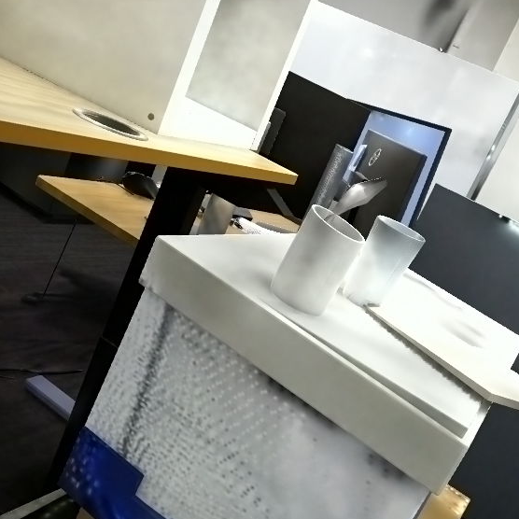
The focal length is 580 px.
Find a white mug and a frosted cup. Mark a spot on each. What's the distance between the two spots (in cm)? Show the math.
White mug: pixel (321, 259), depth: about 52.8 cm
Frosted cup: pixel (398, 253), depth: about 62.4 cm
Gap in the image plane: about 7.9 cm
Depth gap = 62.4 - 52.8 = 9.6 cm
Straight-line distance = sqrt(gap in the image plane^2 + depth gap^2) = sqrt(7.9^2 + 9.6^2) = 12.4 cm
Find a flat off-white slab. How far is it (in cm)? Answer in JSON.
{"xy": [432, 340], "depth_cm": 61.4}
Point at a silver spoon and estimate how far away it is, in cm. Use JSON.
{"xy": [351, 198], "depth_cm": 57.3}
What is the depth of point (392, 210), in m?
1.135
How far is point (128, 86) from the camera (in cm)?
82.4
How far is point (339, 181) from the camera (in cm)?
130.8
